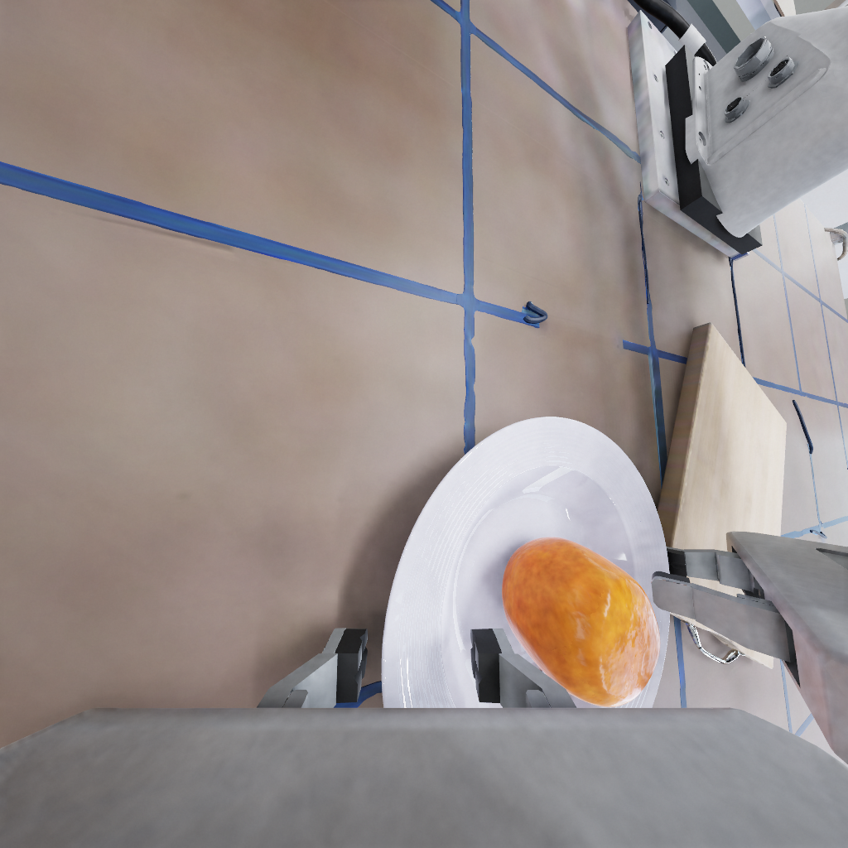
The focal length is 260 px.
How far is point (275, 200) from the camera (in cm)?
14.4
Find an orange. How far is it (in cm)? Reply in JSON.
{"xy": [591, 627], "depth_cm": 11.4}
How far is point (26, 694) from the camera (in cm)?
9.4
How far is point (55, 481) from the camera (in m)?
0.102
